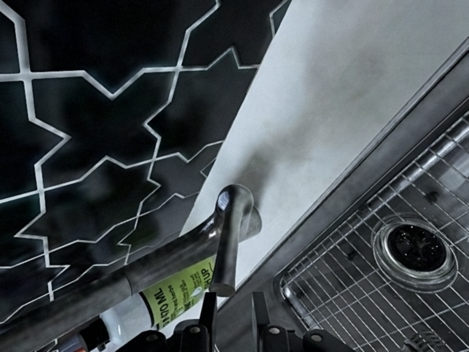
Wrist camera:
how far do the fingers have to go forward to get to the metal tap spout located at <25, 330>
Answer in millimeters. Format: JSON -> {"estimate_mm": 33}
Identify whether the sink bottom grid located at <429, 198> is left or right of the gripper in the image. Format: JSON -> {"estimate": "right"}
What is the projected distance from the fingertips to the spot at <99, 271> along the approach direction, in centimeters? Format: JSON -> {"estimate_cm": 24.2}
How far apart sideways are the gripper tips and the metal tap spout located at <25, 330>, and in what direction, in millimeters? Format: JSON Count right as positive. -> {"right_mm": -155}
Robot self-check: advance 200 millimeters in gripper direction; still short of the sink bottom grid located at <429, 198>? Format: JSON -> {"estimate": true}
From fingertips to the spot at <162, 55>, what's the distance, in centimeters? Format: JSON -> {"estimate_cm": 18.5}
